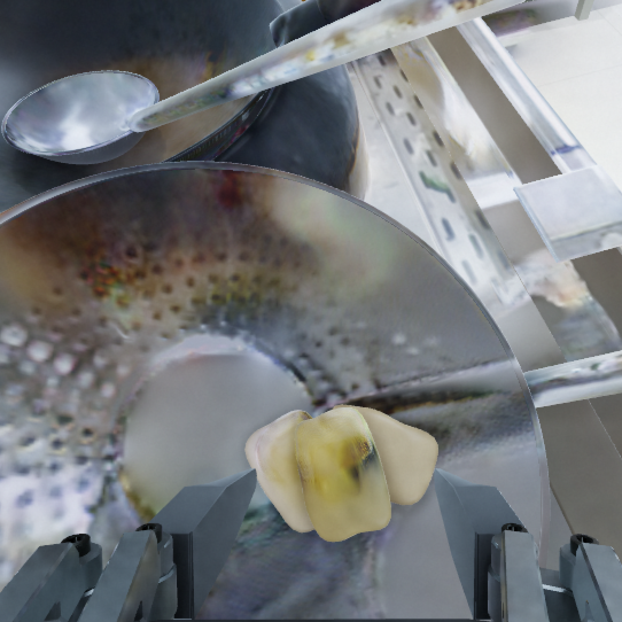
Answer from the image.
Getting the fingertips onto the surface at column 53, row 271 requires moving 14.5 cm left, 7.9 cm up and 5.7 cm forward.
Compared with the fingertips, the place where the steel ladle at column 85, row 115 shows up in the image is higher.
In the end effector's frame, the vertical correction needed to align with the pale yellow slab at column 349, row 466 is 3.4 cm down.
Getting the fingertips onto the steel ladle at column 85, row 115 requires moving 24.1 cm left, 23.4 cm up and 23.7 cm forward.
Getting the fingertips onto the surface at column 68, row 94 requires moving 25.2 cm left, 24.9 cm up and 23.2 cm forward.
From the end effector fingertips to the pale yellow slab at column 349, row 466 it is 10.7 cm.
